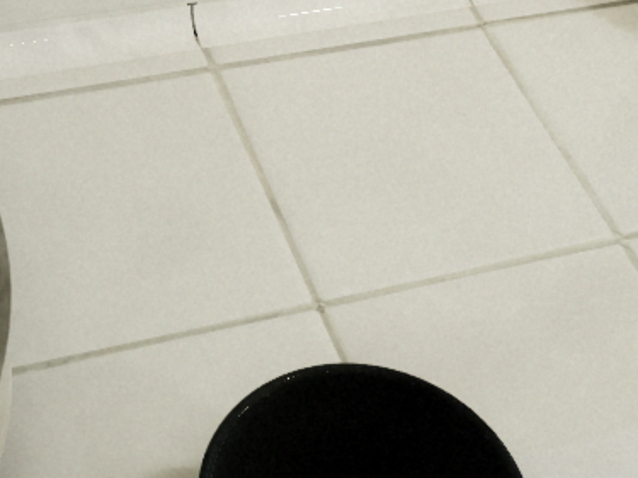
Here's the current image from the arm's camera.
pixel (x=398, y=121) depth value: 17.5 inches
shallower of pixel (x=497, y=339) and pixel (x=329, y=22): Pixel (x=497, y=339)
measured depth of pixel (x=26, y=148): 16.1 inches
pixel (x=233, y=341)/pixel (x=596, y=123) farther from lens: Pixel (x=596, y=123)
